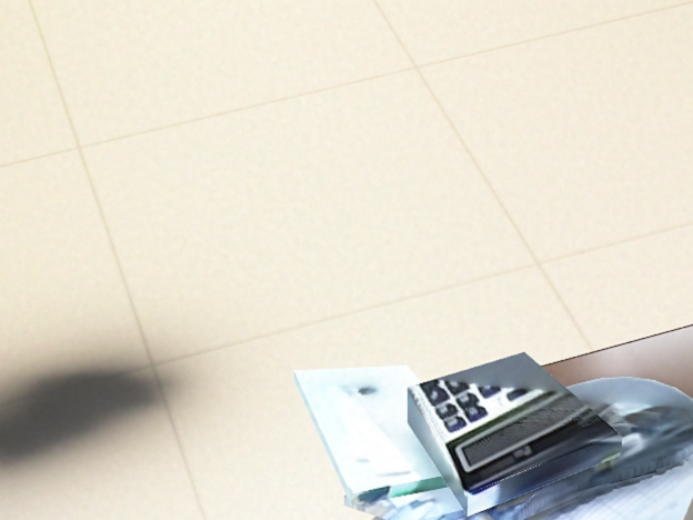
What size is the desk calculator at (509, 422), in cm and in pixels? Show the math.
Physical size ~ 12.3 cm
Endpoints: (428, 455), (576, 396)
Size in the image = sqrt((576 - 428)**2 + (455 - 396)**2) = 159 px
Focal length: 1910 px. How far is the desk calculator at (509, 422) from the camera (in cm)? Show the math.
Distance = focal length * physical size / size in the image = 1910 * 12.3 / 159 = 147.8 cm
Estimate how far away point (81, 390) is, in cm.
274.7
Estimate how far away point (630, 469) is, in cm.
145.8
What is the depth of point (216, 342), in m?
2.81
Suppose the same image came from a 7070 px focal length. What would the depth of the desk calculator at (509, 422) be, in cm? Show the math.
Distance = focal length * physical size / size in the image = 7070 * 12.3 / 159 = 546.9 cm
